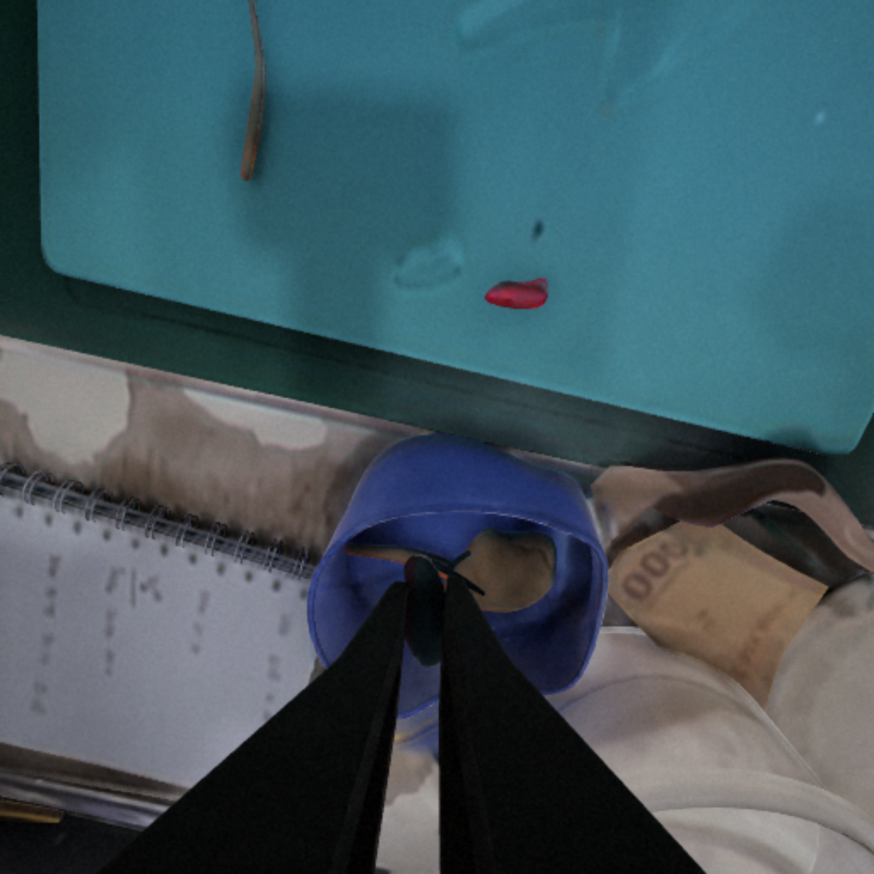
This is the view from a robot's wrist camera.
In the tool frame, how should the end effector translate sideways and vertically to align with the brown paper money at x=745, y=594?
Move 9 cm to the right and 3 cm down.
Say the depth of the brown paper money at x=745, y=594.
Estimated at 16 cm.
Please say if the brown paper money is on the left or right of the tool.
I'm going with right.
